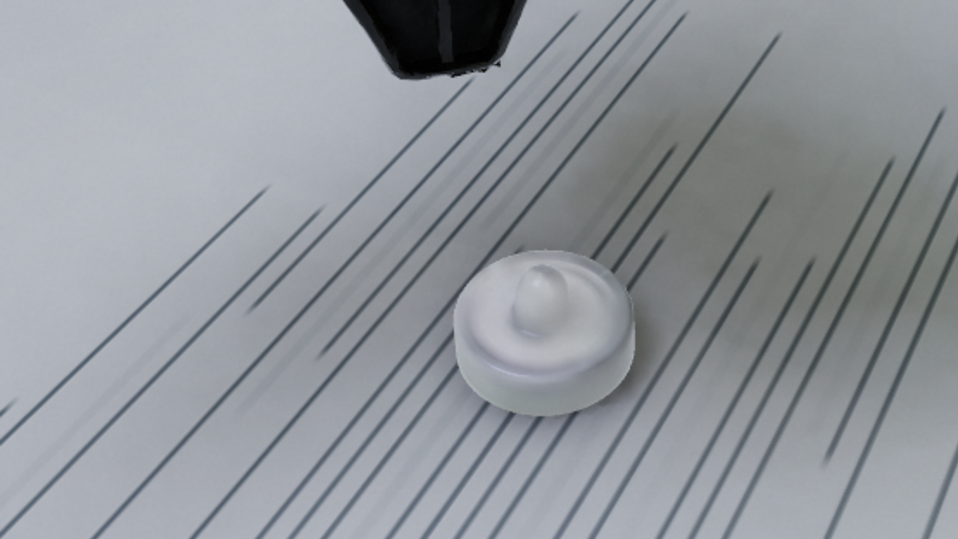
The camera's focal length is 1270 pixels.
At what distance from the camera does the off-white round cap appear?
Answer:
20.2 cm.
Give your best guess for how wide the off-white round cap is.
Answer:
2.9 cm.
